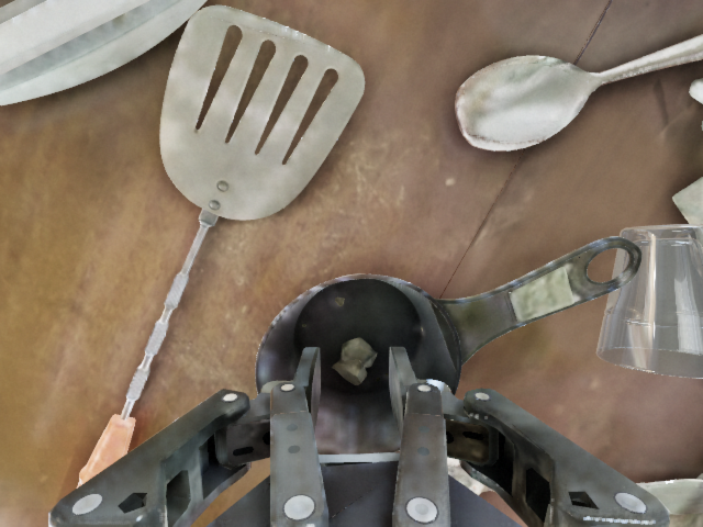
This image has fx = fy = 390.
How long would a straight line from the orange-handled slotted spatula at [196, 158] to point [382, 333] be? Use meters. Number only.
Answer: 0.122
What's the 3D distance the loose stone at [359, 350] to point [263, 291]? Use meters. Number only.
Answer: 0.058
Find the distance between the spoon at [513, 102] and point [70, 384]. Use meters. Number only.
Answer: 0.267
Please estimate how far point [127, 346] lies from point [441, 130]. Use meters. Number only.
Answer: 0.194
